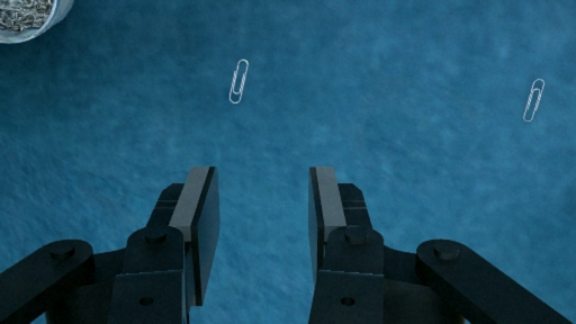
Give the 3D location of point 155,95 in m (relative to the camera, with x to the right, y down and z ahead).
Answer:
(-0.082, -0.042, 0.403)

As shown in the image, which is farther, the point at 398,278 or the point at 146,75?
the point at 146,75

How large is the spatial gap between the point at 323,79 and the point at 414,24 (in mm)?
64

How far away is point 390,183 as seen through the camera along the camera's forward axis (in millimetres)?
431

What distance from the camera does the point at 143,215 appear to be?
1.423 feet

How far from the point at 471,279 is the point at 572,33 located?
1.055 ft

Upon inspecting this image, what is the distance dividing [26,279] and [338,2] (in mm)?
296

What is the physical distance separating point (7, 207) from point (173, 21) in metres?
0.169

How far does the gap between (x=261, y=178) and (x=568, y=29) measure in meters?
0.213

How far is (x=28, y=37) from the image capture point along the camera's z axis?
34.7cm

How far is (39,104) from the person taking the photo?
402 mm

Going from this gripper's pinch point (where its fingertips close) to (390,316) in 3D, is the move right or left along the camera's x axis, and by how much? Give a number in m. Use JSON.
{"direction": "right", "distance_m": 0.029}

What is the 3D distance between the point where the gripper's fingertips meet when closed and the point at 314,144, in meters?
0.242

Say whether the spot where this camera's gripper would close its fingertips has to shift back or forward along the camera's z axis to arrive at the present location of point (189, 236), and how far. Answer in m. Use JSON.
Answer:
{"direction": "back", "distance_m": 0.031}

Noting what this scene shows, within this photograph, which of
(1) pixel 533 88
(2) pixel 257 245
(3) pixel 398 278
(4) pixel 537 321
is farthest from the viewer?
(2) pixel 257 245

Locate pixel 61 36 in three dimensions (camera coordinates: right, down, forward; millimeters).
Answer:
(-136, -75, 387)

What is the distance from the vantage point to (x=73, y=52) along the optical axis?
391 mm

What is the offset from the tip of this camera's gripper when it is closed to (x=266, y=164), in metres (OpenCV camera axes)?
(-0.007, -0.011, 0.244)

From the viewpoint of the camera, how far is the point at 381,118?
16.29 inches

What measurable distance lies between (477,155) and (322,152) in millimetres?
103

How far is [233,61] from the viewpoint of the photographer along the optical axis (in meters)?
0.396

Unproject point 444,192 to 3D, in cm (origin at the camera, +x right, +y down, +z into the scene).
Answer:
(10.6, 2.1, 43.5)

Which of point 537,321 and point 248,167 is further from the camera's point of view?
point 248,167

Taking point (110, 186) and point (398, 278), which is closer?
point (398, 278)

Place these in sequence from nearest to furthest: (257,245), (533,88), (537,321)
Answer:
1. (537,321)
2. (533,88)
3. (257,245)

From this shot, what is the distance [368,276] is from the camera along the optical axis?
118mm

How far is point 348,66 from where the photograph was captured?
400 millimetres
